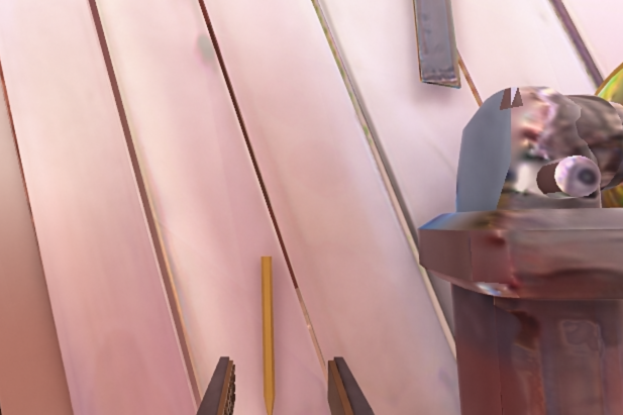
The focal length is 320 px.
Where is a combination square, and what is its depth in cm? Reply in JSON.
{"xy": [437, 14], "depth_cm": 21.0}
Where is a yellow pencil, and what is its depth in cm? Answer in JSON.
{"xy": [270, 397], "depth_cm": 17.6}
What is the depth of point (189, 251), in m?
0.197
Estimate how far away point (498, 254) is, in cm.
12.4
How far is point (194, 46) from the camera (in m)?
0.217
